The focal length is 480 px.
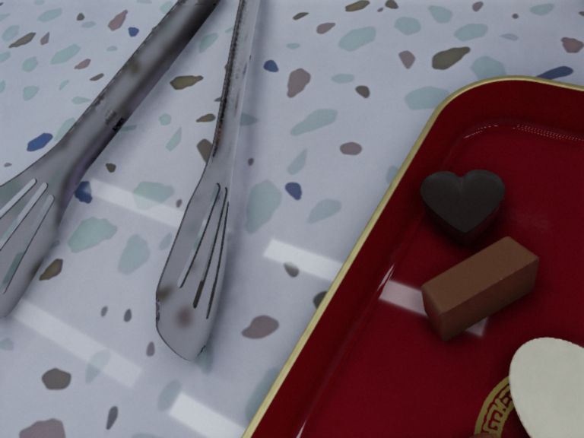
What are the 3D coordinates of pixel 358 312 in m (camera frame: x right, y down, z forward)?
(0.023, 0.033, 0.166)

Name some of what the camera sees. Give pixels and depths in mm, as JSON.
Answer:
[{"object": "brown chocolate", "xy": [448, 295], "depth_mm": 144}, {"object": "dark chocolate", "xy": [477, 204], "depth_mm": 166}]

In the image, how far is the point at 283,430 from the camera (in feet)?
0.484

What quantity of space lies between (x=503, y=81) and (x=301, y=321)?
0.392 ft

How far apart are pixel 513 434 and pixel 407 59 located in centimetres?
17.0

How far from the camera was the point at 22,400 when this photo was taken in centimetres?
18.6

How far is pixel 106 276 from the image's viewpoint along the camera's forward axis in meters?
0.208

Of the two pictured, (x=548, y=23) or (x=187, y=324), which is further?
(x=548, y=23)

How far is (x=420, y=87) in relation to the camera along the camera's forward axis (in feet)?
0.731

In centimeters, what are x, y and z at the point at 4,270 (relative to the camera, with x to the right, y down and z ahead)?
(-12.3, 2.2, 20.6)

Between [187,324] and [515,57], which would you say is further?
[515,57]

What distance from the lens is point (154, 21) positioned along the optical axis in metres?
0.307

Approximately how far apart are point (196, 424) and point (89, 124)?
0.150m

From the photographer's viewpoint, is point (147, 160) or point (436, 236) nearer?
point (436, 236)

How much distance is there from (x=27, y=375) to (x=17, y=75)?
0.688ft

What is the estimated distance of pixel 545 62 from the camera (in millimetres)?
213

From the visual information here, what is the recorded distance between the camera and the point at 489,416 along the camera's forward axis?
14.2 centimetres

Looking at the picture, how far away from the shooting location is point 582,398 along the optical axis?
0.419ft
